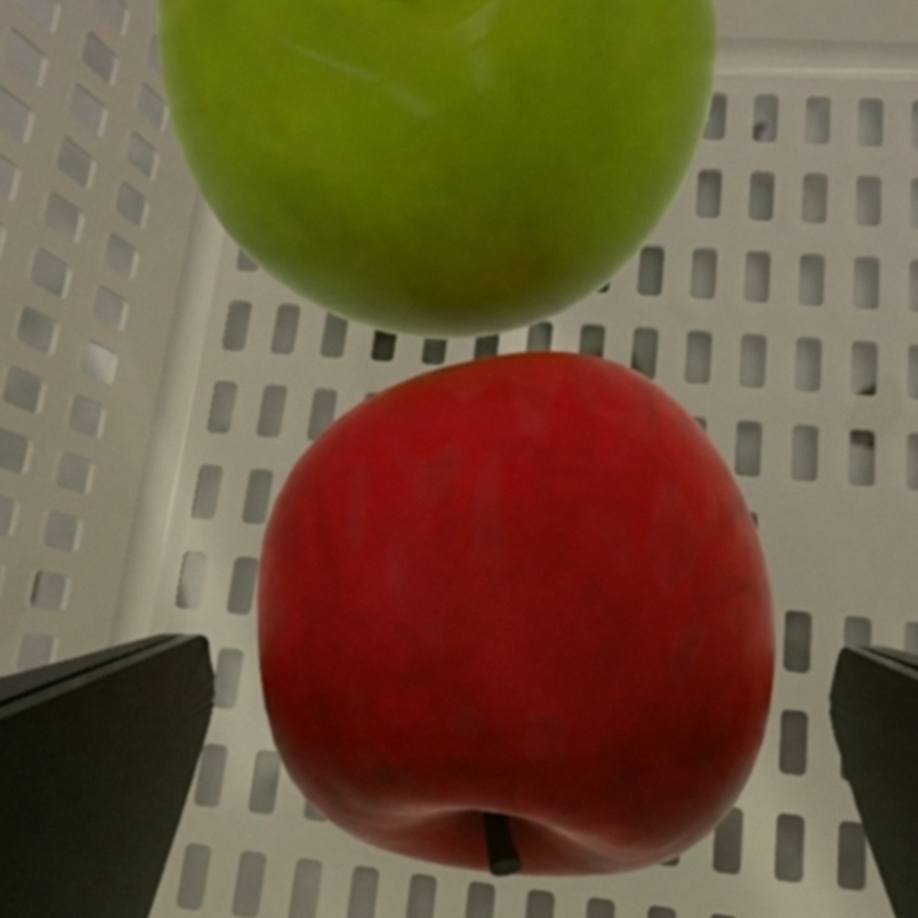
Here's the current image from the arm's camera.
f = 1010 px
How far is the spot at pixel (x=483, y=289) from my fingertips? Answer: 45 millimetres
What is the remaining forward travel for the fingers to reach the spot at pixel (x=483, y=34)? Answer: 30 millimetres
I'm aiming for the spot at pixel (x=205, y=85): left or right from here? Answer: Left
